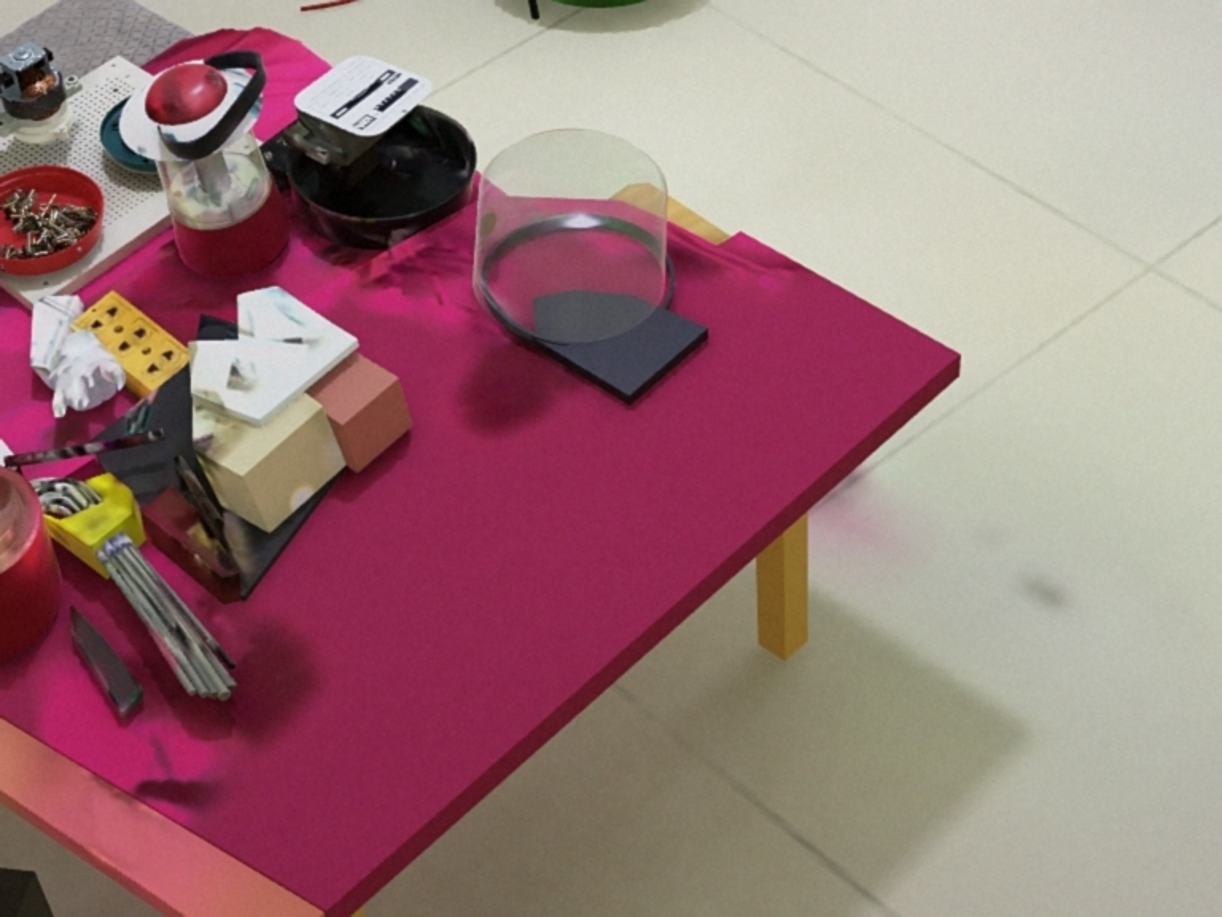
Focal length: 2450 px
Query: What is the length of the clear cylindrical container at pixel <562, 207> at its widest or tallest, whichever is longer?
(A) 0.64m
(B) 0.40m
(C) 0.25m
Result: (C) 0.25m
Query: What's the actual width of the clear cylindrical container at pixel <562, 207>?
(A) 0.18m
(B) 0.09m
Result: (A) 0.18m
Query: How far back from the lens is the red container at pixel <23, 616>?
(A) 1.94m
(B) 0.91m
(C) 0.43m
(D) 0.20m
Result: (A) 1.94m
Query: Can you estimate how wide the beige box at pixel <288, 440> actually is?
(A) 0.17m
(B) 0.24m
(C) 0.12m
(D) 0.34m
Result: (A) 0.17m
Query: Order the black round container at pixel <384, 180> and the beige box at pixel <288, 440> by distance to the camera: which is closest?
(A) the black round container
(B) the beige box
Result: (B) the beige box
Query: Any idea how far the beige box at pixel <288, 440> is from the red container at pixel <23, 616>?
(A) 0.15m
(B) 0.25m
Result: (B) 0.25m
